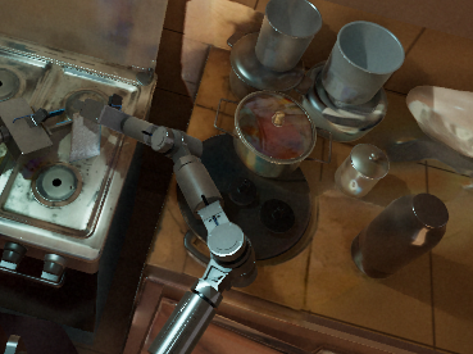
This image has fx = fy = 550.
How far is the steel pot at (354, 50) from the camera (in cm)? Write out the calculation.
Physical span ≈ 20.2 cm
Edge pixels: (329, 93), (387, 29)
Span in the image = √((387 - 329)² + (93 - 29)²) = 86 px
Depth = focal length × physical span / span in the image = 550 × 20.2 / 86 = 129.2 cm
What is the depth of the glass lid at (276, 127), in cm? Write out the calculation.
Physical span ≈ 19.0 cm
Edge pixels: (246, 97), (304, 155)
Span in the image = √((304 - 246)² + (155 - 97)²) = 82 px
Depth = focal length × physical span / span in the image = 550 × 19.0 / 82 = 127.4 cm
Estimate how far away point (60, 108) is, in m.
1.376
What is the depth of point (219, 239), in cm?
91.9
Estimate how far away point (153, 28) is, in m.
1.405
